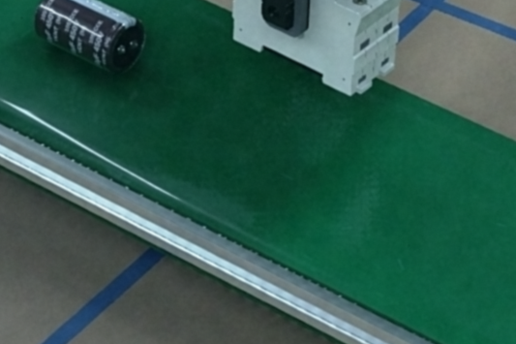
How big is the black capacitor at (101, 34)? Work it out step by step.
Real size ≈ 5.8 cm
Edges: (38, 4), (140, 53)
Size in pixels = √((140 − 38)² + (53 − 4)²) = 113 px
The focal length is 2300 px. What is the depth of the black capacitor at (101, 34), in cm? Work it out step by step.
Distance = focal length × real size ÷ size in pixels = 2300 × 5.8 ÷ 113 = 118.1 cm
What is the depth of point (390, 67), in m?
1.101
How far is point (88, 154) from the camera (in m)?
1.123
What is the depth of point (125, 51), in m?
1.176
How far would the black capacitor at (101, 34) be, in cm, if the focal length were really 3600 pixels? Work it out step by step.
Distance = focal length × real size ÷ size in pixels = 3600 × 5.8 ÷ 113 = 184.8 cm
